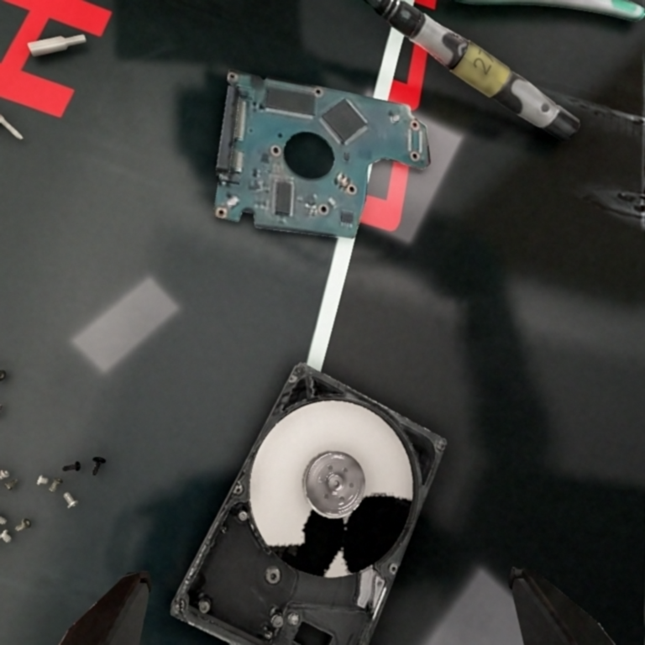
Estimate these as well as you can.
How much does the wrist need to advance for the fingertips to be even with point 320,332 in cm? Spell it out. Eleven centimetres.
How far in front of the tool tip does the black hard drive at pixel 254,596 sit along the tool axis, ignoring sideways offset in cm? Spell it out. Four centimetres.
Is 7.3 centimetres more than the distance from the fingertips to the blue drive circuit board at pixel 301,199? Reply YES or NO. NO.
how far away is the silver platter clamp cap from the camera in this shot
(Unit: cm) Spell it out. Nineteen centimetres.
